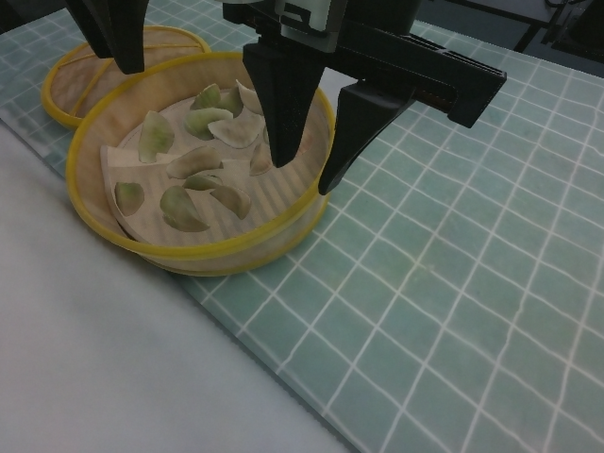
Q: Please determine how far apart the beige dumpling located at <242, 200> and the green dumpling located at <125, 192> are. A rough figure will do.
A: 12 cm
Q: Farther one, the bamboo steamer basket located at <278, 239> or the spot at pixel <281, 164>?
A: the bamboo steamer basket located at <278, 239>
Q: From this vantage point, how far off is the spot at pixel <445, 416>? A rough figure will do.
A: 18 cm
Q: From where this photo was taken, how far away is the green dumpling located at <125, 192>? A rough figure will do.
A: 23 cm
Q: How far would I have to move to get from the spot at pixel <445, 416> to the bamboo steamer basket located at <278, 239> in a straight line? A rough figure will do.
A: 19 cm
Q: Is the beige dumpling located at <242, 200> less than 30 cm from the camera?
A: yes
